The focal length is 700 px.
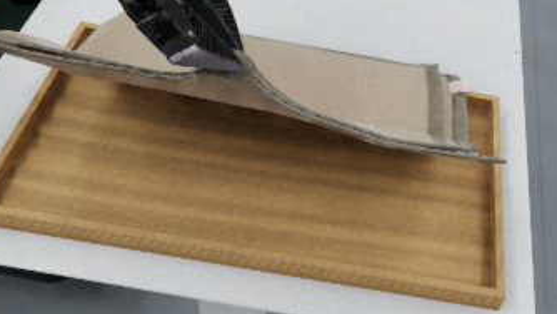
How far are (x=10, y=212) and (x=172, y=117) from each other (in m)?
0.183

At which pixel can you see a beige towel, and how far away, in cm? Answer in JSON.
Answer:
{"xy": [427, 112], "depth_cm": 71.9}

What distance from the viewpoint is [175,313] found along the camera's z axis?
1.495 m

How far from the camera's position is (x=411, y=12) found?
91.3cm

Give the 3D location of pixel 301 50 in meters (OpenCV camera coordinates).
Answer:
(0.027, -0.124, 0.812)

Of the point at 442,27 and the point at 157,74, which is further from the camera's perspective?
the point at 442,27

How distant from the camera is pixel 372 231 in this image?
2.262 feet

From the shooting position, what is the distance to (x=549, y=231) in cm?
165.8

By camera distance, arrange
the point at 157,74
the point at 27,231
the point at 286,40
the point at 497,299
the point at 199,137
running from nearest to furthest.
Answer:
1. the point at 157,74
2. the point at 497,299
3. the point at 27,231
4. the point at 199,137
5. the point at 286,40

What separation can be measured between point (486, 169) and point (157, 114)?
0.359 metres

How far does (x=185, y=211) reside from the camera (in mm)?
697

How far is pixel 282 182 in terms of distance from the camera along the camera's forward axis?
72.2 cm

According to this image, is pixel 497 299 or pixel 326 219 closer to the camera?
pixel 497 299

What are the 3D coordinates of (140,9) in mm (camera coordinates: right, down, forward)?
(-90, -99, 479)

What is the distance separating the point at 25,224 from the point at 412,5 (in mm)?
542

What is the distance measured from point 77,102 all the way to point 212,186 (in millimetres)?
180

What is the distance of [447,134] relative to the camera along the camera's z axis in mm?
704

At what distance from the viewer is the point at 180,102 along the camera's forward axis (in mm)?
783

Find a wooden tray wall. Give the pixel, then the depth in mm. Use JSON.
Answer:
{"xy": [219, 249], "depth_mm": 652}
